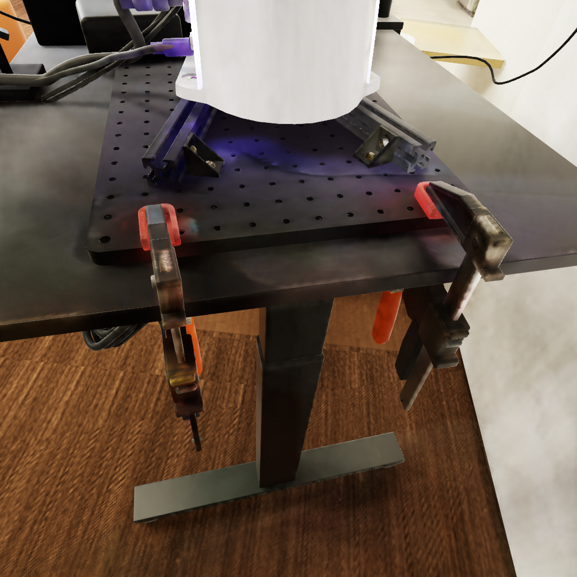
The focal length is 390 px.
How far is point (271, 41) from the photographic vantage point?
10.82 inches

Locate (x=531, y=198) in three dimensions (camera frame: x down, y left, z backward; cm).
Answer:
(-8.2, -22.0, -35.1)

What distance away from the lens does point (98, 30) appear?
1.477 feet

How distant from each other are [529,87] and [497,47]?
315mm

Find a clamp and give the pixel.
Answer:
(426, 329)

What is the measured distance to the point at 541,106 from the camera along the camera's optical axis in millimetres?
899

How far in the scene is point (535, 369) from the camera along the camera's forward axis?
2.683ft

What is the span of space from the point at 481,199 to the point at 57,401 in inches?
42.58

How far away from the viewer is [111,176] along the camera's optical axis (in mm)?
316

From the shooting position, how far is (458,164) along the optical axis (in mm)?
386

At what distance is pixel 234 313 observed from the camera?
1234 mm

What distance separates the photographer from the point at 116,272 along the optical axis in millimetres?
261

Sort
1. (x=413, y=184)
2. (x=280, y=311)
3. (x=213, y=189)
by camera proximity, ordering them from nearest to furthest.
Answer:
(x=213, y=189)
(x=413, y=184)
(x=280, y=311)

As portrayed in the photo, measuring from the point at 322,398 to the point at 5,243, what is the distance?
899 millimetres

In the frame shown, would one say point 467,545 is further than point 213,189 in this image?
Yes

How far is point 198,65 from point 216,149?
0.069 m

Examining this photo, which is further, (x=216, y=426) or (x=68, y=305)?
(x=216, y=426)

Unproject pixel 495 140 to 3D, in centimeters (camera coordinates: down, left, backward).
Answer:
(-16.3, -22.8, -42.6)
